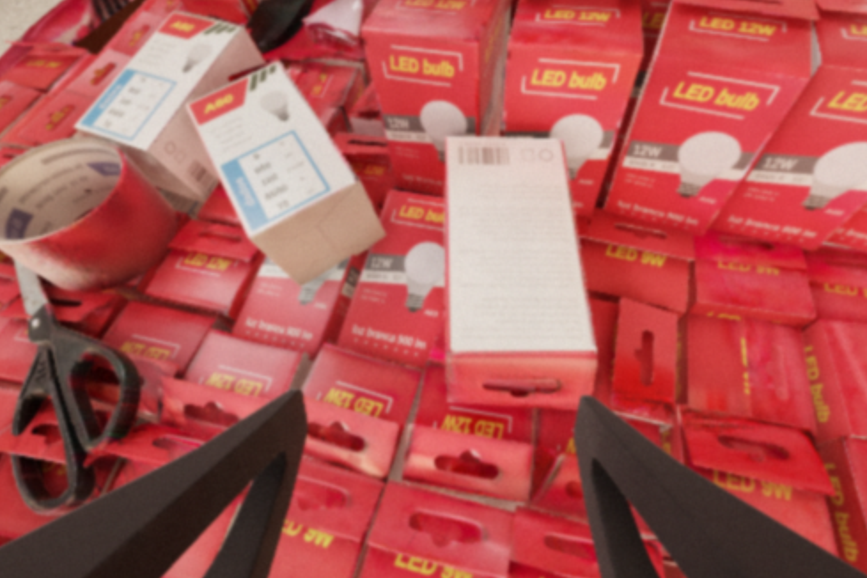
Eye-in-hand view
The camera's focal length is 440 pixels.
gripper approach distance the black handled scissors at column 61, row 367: 87 mm
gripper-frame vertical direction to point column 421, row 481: down
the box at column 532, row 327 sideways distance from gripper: 33 mm right
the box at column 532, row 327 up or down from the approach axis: down
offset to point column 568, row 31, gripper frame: 53 mm right; 93 mm up; 139 mm forward
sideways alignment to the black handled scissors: 193 mm left
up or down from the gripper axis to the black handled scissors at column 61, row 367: down
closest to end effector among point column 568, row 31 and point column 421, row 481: point column 421, row 481
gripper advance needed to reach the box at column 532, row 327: 56 mm
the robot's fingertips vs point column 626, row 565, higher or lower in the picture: higher
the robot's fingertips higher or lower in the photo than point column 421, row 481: higher
